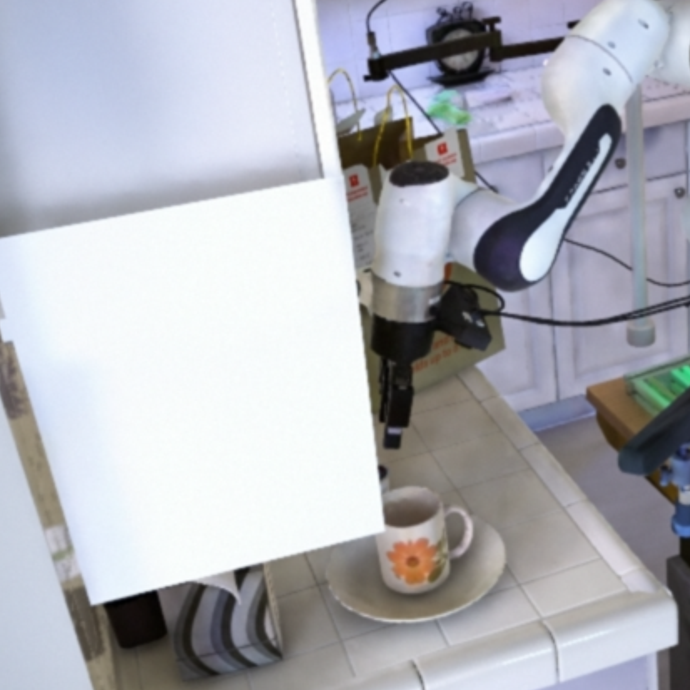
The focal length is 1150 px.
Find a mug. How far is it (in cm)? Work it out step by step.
Position in the image: (405, 512)
Edge pixels: (424, 487), (424, 591)
Size in pixels = 591 − 487 = 104 px
Physical size ≈ 12.1 cm
Depth = focal length × physical size / size in pixels = 1150 × 12.1 / 104 = 133.8 cm
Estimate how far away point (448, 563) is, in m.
1.38
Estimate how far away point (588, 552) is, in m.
1.41
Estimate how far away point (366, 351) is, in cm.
172.3
